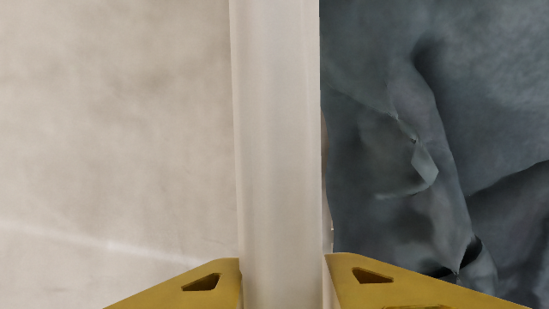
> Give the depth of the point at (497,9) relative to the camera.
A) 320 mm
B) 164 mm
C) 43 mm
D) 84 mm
B
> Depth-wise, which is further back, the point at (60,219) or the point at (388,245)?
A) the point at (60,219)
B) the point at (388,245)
A
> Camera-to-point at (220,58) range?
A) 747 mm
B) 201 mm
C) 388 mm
B
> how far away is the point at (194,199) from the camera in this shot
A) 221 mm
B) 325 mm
A
